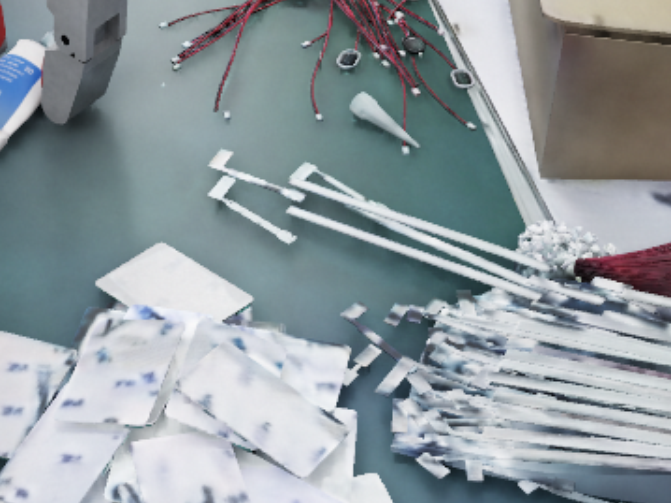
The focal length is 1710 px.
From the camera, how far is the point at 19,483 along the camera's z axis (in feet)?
2.41

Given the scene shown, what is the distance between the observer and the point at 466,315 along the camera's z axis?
816 millimetres

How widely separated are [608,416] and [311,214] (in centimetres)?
20.4

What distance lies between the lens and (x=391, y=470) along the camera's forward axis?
2.531 feet

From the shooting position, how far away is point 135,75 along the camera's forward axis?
99.1 centimetres

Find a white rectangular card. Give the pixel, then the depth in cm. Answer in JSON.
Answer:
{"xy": [113, 382], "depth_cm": 77.0}

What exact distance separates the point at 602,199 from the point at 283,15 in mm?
243

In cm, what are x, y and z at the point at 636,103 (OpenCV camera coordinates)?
(15.4, -7.5, 89.3)

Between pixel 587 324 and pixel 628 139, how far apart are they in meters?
0.14

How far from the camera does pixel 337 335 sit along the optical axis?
836 mm

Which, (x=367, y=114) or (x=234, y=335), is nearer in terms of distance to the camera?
(x=234, y=335)

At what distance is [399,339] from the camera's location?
2.740 ft

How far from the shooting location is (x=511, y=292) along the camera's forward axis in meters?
0.84

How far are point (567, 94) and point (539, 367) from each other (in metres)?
0.17

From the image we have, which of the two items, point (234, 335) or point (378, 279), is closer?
point (234, 335)

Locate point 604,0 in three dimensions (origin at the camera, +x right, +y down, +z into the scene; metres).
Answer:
(0.135, -0.126, 0.877)

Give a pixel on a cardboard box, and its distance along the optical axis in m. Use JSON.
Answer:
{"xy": [638, 17], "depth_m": 0.870}

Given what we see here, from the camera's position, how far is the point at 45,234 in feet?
2.90
